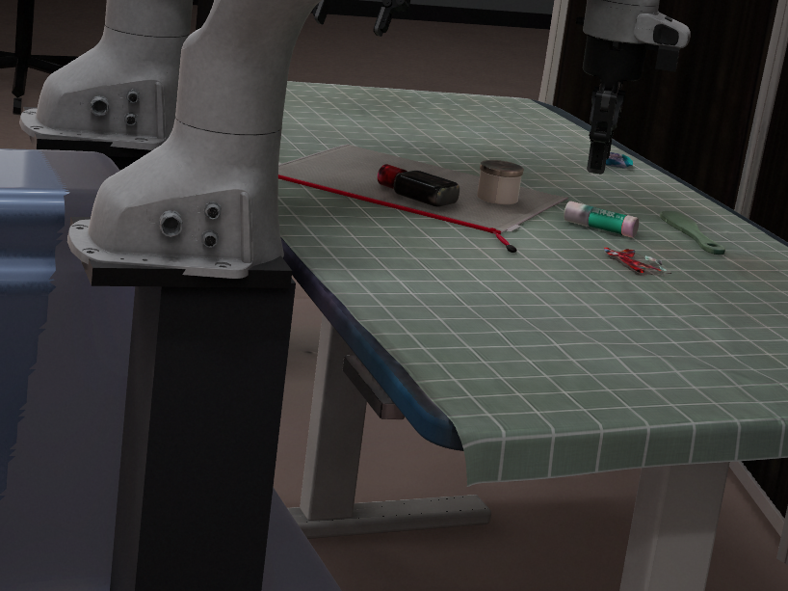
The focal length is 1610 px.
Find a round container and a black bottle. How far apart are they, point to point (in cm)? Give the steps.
Round container: pixel (486, 189), depth ≈ 208.4 cm
Black bottle: pixel (448, 189), depth ≈ 203.1 cm
Gap across the image ≈ 4.8 cm
Depth gap = 208.4 - 203.1 = 5.3 cm
Straight-line distance = sqrt(gap across the image^2 + depth gap^2) = sqrt(4.8^2 + 5.3^2) = 7.2 cm
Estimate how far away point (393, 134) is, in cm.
240.4
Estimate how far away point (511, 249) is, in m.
1.89
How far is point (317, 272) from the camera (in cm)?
172.5
